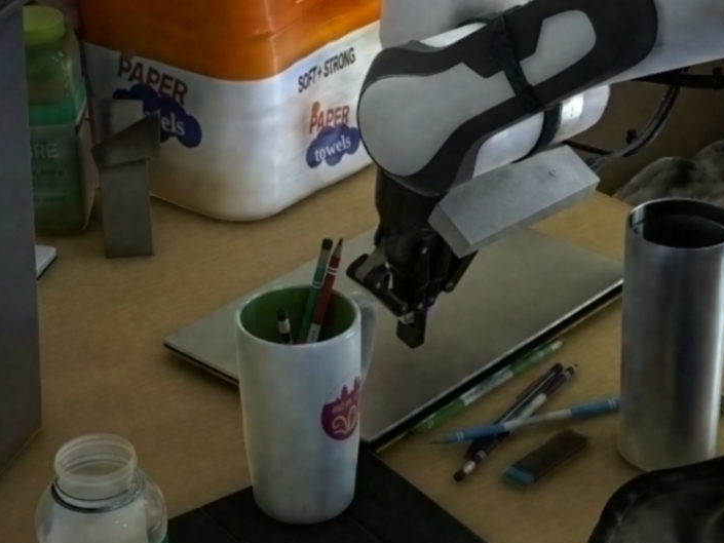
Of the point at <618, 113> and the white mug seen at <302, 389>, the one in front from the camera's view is the white mug seen at <302, 389>.
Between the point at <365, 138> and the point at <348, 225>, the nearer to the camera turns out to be the point at <365, 138>.
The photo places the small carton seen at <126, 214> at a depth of 1.7 m.
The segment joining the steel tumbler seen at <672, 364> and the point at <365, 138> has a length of 0.3 m.
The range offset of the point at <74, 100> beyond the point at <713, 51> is 0.6 m.
